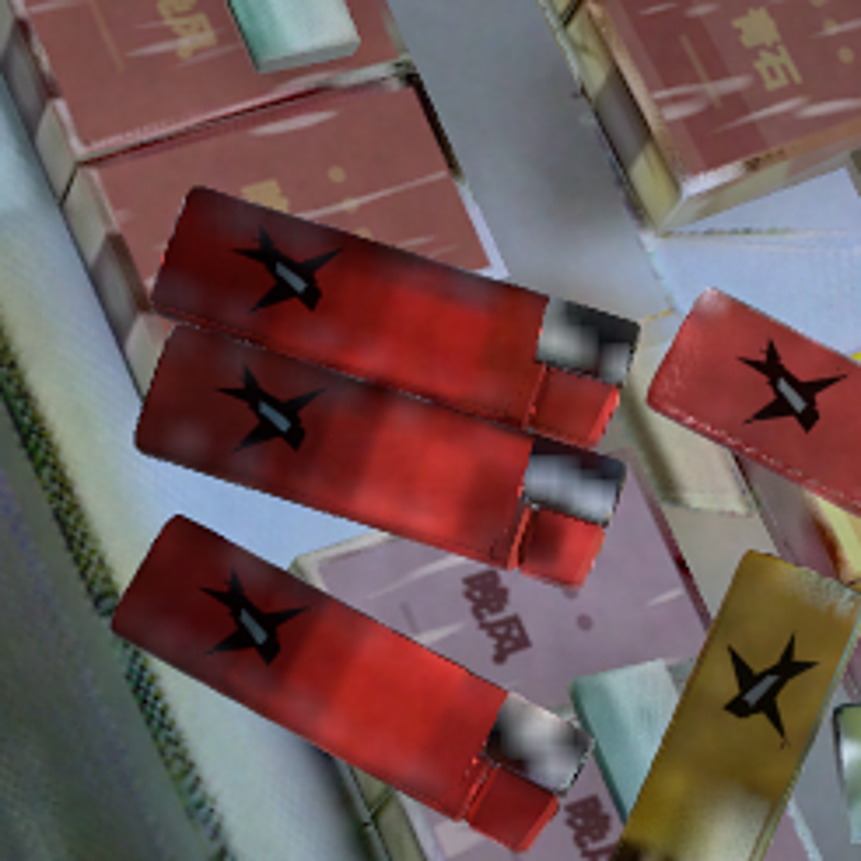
The estimate for the length of the red lighter located at (372,684) is 0.08 metres.
The physical width of the red lighter located at (372,684) comes out to 0.02 metres.
The distance separating the yellow lighter located at (775,642) and the red lighter located at (372,684) is roughly 0.07 metres.
